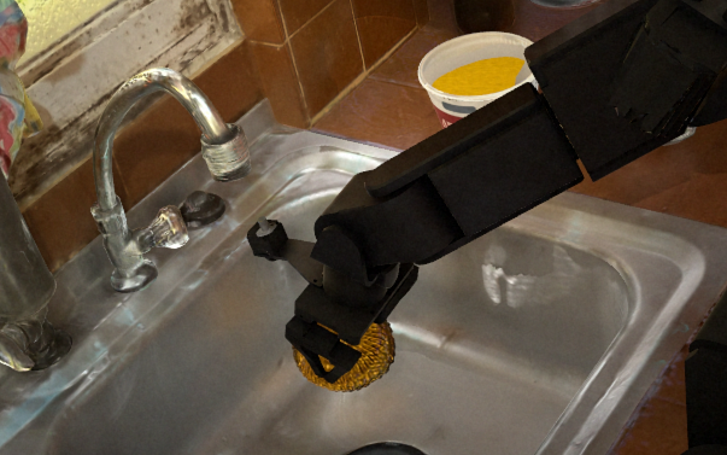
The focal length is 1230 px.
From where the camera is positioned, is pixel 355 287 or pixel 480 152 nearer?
pixel 480 152

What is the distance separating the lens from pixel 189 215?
113.8cm

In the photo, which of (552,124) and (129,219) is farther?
(129,219)

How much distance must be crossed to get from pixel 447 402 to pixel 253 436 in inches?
7.13

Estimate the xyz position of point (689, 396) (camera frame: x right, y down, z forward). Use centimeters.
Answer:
(9.7, 5.0, 36.8)

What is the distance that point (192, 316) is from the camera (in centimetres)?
108.2

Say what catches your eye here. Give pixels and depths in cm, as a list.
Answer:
- chrome gooseneck tap (228, 164): 88.8 cm
- tap knob (168, 232): 106.0 cm
- black knob (195, 202): 113.4 cm

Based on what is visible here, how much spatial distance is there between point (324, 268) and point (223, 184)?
0.193 meters

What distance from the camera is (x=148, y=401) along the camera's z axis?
105.8 cm

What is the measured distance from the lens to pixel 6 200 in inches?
36.32

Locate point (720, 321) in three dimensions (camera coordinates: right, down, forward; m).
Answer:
(0.104, 0.027, 0.360)

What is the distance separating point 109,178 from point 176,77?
0.167 metres

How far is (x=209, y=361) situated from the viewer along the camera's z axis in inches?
43.70

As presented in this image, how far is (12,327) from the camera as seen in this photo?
0.947 m

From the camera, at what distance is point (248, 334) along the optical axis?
114.6 cm

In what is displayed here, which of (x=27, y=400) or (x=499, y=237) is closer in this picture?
(x=27, y=400)

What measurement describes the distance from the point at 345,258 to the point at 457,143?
0.139m

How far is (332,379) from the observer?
3.600 ft
